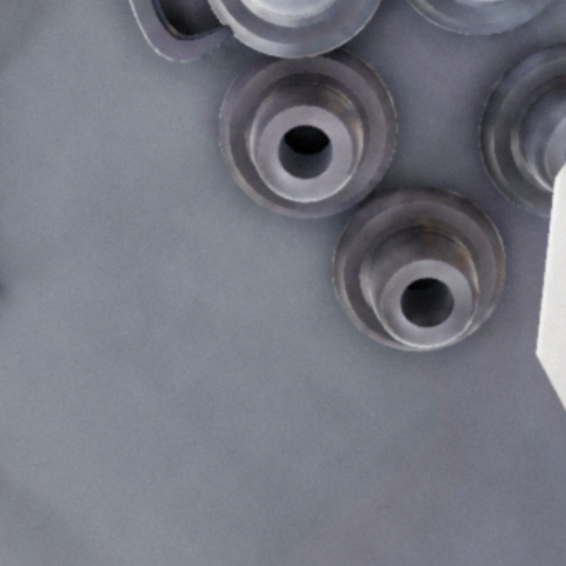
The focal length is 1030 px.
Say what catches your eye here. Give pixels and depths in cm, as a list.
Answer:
- single rubber stopper (251, 123): 18.8 cm

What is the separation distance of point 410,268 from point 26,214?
7.6 centimetres

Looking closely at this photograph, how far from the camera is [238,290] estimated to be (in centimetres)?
20.5

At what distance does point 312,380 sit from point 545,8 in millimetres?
84

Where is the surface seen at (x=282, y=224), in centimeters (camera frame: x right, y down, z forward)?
(0.0, -1.1, 20.0)

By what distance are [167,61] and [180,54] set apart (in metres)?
0.01

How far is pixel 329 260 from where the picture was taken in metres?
0.20

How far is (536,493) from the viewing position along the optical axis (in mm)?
217

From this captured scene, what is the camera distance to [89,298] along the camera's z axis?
0.678ft

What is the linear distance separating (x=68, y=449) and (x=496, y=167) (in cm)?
10.5

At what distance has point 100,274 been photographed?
0.20m

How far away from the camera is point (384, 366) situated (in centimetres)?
20.9

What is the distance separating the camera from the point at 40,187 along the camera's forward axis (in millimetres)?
199

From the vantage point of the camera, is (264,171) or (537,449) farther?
(537,449)

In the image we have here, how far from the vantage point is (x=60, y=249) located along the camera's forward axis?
8.00 inches

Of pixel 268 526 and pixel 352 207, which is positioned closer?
pixel 352 207

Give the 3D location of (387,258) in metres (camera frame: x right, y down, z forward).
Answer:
(0.019, -0.004, 0.186)

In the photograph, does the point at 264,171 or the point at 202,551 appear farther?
the point at 202,551
